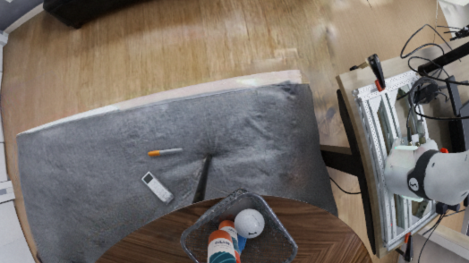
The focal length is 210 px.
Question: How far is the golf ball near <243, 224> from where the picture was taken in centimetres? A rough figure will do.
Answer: 27 centimetres

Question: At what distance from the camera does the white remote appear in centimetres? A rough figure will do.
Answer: 78 centimetres

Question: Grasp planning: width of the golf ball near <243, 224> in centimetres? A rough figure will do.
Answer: 4 centimetres

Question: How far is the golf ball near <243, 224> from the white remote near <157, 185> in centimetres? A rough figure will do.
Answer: 60 centimetres

